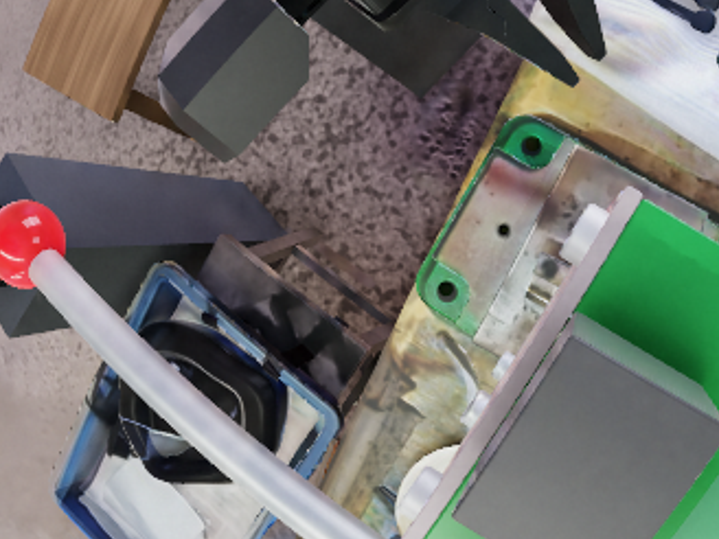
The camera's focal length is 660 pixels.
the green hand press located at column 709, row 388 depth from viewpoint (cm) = 9
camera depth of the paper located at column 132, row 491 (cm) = 88
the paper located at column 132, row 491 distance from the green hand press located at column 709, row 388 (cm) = 92
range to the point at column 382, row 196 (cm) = 107
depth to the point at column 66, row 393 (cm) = 134
